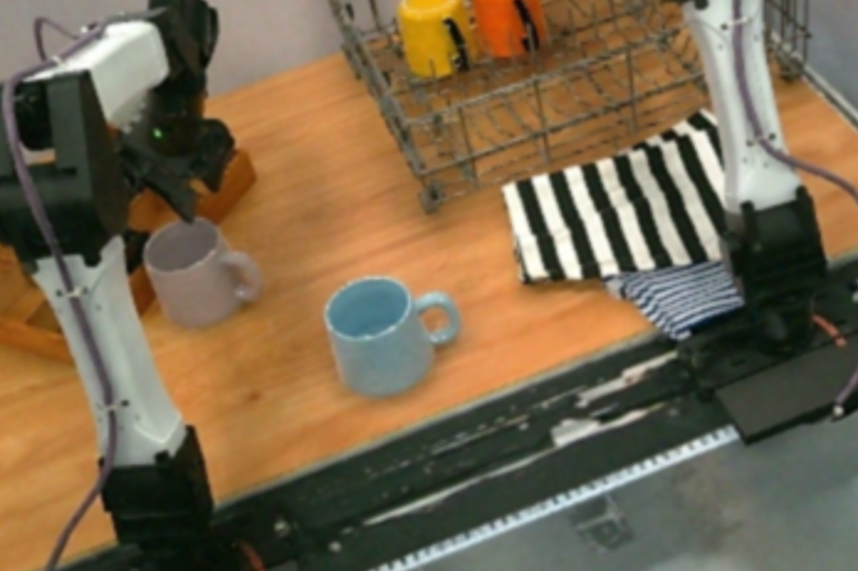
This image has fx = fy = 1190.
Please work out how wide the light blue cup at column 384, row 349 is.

0.4 ft.

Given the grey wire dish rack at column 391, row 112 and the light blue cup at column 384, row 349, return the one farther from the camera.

The grey wire dish rack.

